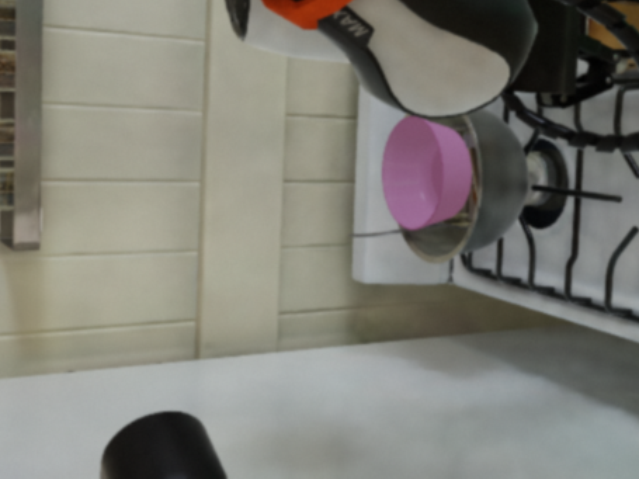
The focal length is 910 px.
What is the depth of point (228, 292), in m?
1.086
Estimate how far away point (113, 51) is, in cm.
101.7
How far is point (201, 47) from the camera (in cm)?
107.0
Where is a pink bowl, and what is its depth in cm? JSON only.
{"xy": [410, 169], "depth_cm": 101.0}
